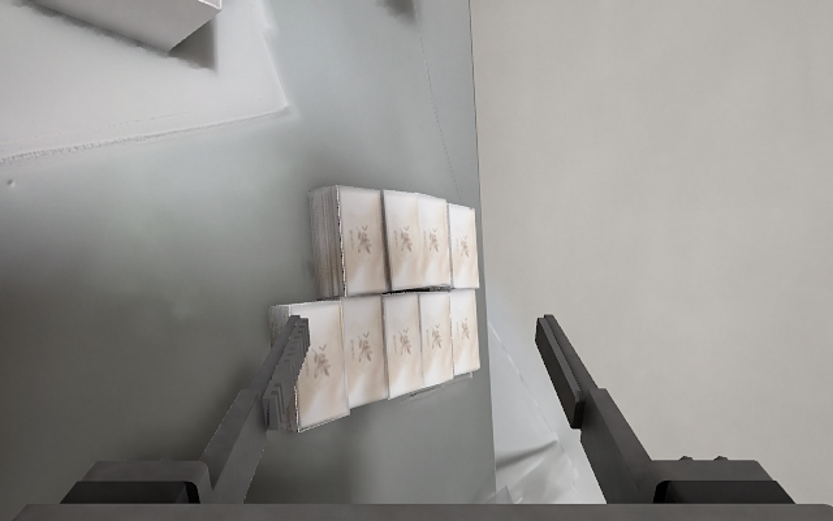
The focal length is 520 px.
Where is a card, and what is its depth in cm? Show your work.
Position in the image: (372, 276)
Edge pixels: (357, 187), (366, 294)
Span in pixels = √((366 - 357)² + (294 - 187)²) = 107 px
Physical span ≈ 9.0 cm
Distance = focal length · physical span / span in pixels = 520 · 9.0 / 107 = 43.7 cm
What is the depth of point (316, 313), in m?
0.390
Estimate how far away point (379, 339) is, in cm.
44.3
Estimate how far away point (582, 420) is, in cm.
16.0
